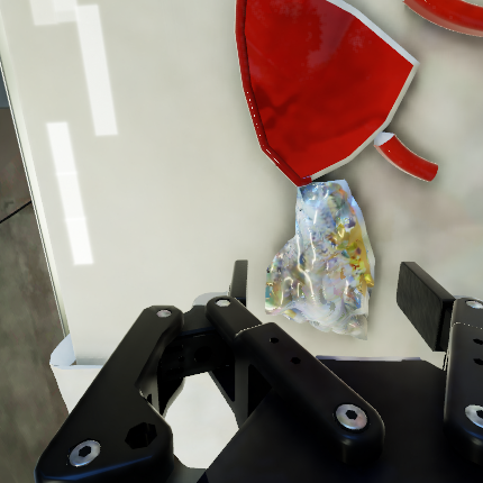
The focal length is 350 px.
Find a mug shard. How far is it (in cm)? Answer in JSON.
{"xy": [419, 166], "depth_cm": 16.0}
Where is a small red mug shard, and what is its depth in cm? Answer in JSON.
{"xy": [457, 16], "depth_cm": 14.5}
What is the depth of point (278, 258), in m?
0.173
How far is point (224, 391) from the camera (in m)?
0.107
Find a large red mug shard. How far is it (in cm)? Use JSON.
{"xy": [344, 93], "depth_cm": 16.1}
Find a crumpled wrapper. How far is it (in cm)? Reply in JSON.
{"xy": [326, 225], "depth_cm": 16.5}
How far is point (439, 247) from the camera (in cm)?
18.5
